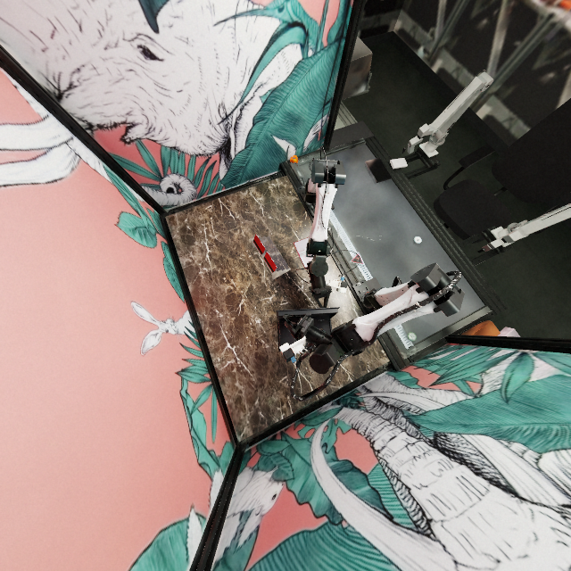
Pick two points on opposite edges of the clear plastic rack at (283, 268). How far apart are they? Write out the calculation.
True span ≈ 21.2 cm
Opposite edges: (262, 236), (281, 274)
Span in the image = √((281 - 262)² + (274 - 236)²) = 42 px
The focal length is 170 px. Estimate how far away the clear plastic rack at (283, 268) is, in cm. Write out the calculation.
Distance from the camera = focal length · true span / span in the image = 170 · 21.2 / 42 = 85.8 cm
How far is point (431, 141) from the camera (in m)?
0.93
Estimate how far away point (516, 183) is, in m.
1.19
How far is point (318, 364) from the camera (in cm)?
44.7
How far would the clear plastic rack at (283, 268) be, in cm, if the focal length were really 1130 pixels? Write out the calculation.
Distance from the camera = focal length · true span / span in the image = 1130 · 21.2 / 42 = 570.4 cm
